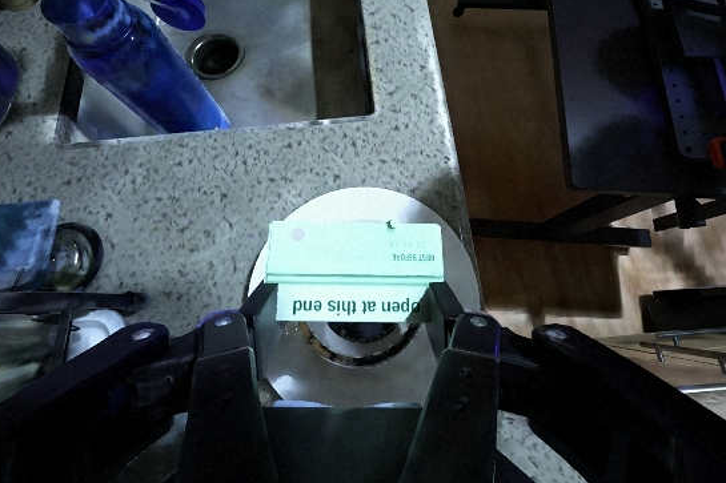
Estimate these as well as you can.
the blue water bottle at pixel (125,57) lateral offset from jaws:
24.2 cm left
axial distance tip to the blue water bottle at pixel (125,57):
23.5 cm
up/down move to align with the blue water bottle at pixel (125,57) (tool frame):
15.0 cm up
